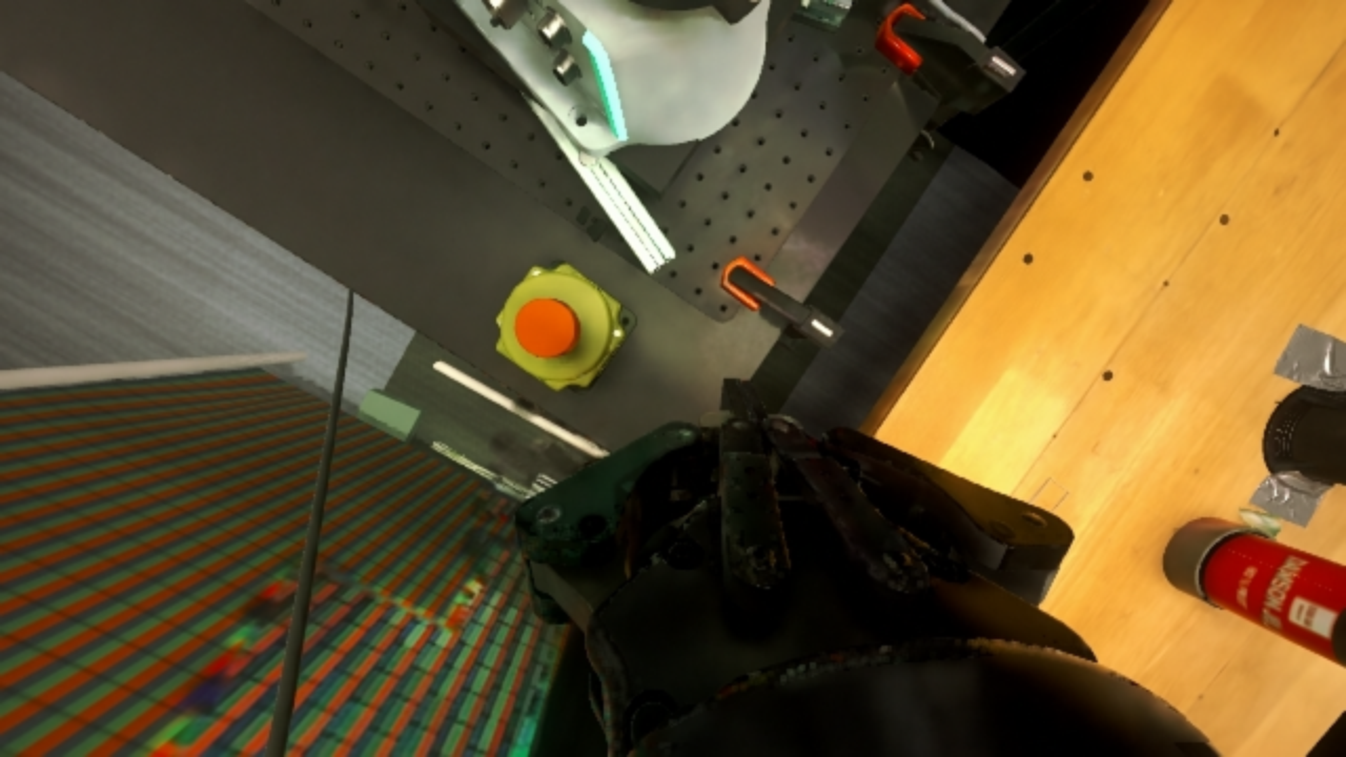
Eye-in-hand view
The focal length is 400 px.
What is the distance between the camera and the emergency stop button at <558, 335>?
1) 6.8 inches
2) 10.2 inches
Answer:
2
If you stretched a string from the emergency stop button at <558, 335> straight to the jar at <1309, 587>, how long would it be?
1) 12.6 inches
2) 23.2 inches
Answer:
2
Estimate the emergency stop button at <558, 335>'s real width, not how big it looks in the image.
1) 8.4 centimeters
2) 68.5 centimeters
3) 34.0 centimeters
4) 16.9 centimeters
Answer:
1
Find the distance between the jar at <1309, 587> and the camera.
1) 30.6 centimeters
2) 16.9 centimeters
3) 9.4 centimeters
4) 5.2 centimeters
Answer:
1
